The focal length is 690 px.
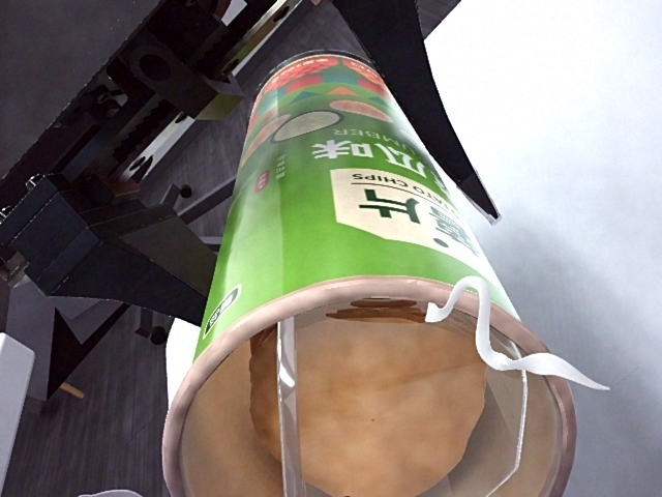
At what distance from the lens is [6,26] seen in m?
0.105

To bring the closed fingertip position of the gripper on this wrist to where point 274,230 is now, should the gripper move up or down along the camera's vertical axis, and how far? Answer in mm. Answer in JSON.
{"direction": "up", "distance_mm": 46}

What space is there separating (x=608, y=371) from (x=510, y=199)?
10.8 centimetres

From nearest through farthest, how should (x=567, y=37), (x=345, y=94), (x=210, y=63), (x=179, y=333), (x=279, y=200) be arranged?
(x=279, y=200)
(x=210, y=63)
(x=345, y=94)
(x=567, y=37)
(x=179, y=333)

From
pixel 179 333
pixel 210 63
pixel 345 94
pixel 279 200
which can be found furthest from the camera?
pixel 179 333

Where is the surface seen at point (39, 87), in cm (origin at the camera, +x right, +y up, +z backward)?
(-4.6, 2.5, -11.0)

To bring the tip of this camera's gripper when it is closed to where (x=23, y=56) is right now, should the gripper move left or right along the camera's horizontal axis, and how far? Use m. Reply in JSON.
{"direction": "left", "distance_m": 0.038}

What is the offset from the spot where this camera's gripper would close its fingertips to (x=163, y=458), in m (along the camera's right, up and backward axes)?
(-0.017, 0.009, -0.004)

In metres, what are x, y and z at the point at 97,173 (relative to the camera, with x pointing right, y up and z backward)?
(-0.068, 0.022, -0.201)

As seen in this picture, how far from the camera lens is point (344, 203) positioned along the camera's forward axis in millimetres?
132

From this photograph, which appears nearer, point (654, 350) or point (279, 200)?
point (279, 200)

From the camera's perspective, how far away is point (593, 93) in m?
0.313

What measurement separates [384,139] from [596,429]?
11.4 centimetres

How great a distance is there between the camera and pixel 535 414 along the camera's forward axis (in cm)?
12.9

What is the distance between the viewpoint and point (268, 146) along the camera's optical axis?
188mm

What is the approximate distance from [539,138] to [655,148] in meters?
0.064

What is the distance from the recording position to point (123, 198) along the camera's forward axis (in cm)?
20.9

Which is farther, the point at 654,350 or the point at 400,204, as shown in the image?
the point at 654,350

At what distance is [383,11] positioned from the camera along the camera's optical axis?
0.550 feet

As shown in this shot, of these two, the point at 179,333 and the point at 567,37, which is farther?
the point at 179,333

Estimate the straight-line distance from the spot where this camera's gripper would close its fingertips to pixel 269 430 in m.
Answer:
0.032

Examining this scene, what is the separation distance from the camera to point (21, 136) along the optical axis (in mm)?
113

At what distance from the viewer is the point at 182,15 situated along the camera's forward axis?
0.181 metres

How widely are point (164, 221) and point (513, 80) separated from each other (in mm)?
225

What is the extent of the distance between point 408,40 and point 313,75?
78mm

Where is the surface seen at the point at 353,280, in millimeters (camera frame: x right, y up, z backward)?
(3, -5, -100)

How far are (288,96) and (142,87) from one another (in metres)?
0.058
